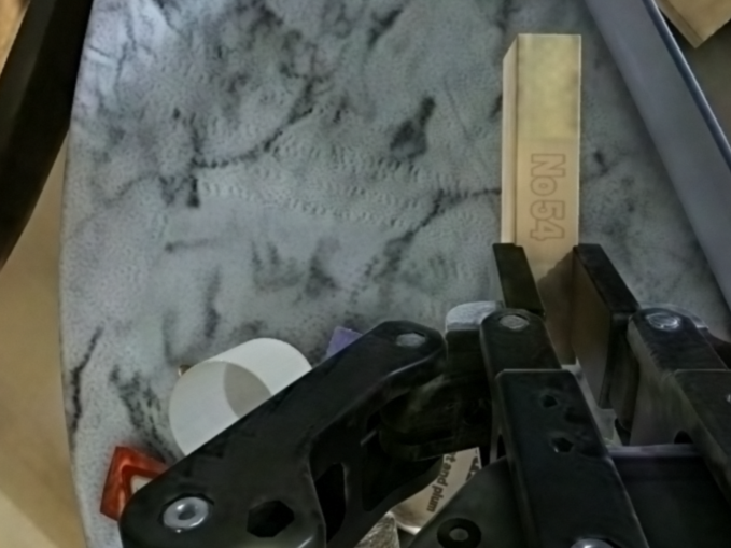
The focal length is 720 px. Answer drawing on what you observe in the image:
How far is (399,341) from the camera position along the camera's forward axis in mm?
119

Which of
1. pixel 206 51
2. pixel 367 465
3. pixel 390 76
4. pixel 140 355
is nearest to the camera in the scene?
pixel 367 465

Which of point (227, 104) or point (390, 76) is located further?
point (227, 104)

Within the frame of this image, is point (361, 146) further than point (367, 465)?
Yes

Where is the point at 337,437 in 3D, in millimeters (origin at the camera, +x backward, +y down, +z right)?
(-101, 23, -4)

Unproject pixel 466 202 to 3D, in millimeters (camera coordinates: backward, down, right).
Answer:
(-302, -30, 43)

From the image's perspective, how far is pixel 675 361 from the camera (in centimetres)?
11.0

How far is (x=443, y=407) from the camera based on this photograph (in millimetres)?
120

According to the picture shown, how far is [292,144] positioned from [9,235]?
0.648ft

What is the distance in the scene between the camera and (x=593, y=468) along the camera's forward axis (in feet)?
0.268

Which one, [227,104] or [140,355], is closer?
[227,104]

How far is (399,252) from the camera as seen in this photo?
0.312 meters

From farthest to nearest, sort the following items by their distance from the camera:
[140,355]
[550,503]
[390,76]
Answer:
[140,355]
[390,76]
[550,503]

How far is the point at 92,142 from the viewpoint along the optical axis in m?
0.345

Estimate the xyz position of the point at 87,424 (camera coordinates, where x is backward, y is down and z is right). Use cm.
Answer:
(-36.2, 7.3, -13.4)

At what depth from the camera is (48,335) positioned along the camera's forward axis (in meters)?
1.252

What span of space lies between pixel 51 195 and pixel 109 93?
0.968 meters

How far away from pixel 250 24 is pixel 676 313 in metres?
0.251

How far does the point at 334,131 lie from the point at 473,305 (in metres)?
0.189

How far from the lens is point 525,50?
0.517 ft

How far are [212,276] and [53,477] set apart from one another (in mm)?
1104

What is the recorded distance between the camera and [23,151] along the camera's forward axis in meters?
0.394

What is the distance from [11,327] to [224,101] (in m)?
1.097
